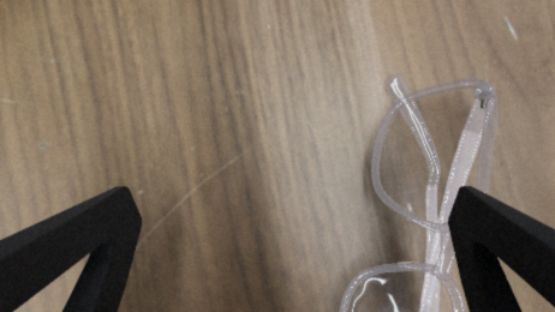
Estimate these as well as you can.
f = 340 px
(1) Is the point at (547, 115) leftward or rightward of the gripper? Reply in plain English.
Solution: From the hand's current position, the point at (547, 115) is to the right.
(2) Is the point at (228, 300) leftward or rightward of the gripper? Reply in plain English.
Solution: From the hand's current position, the point at (228, 300) is to the left.
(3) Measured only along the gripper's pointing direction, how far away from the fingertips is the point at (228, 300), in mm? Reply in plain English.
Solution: Looking down the gripper's axis, the fingertips are behind the point at (228, 300) by 15 mm.
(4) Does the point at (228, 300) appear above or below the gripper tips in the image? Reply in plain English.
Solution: The point at (228, 300) appears below the gripper tips in the image.
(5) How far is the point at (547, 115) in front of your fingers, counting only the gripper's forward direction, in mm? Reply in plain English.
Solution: The approach-axis offset between the TCP and the point at (547, 115) is 69 mm.
